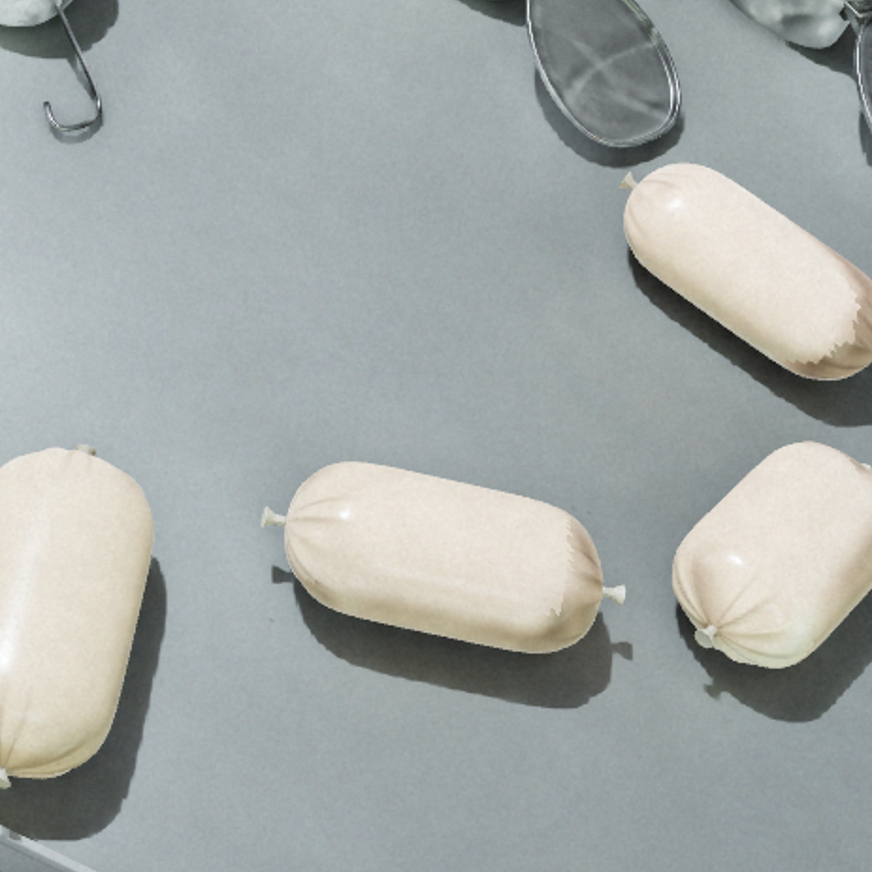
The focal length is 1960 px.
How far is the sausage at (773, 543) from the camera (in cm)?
111.8
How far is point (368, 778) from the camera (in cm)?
110.0
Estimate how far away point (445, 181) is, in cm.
139.3
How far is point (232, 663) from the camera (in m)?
1.127
